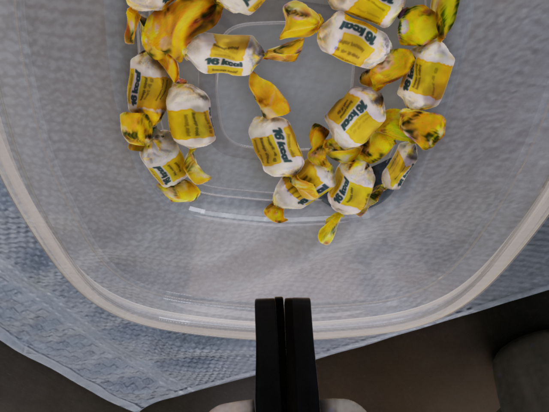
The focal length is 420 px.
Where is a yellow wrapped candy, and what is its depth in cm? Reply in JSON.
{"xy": [345, 124], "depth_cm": 16.6}
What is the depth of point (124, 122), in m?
0.160
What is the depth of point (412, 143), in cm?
17.5
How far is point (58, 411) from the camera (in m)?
0.358
